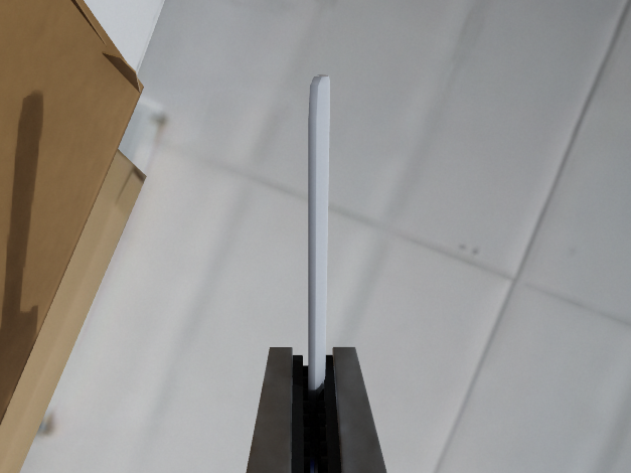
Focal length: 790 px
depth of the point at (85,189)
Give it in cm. roughly 20.5 cm
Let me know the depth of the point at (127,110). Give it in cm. roughly 21.4 cm
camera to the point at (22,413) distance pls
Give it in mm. roughly 368 mm
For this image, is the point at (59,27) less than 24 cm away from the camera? yep
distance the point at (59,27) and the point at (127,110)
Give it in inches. roughly 2.2 in
